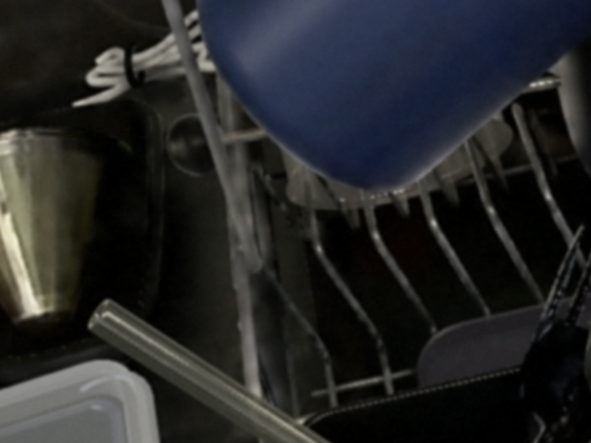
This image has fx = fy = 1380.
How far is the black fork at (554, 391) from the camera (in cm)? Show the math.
Physical size ≈ 2.3 cm
Edges: (517, 376), (587, 404)
Apparent size = √((587 - 517)² + (404 - 376)²) = 75 px
Depth = focal length × physical size / apparent size = 1380 × 2.3 / 75 = 42.3 cm
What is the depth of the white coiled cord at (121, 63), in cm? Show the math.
Physical size ≈ 2.7 cm
Edges: (115, 47), (130, 88)
Apparent size = √((130 - 115)² + (88 - 47)²) = 44 px
Depth = focal length × physical size / apparent size = 1380 × 2.7 / 44 = 84.7 cm
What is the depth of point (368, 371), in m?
0.626
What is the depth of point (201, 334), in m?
0.683
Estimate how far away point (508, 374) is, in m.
0.425
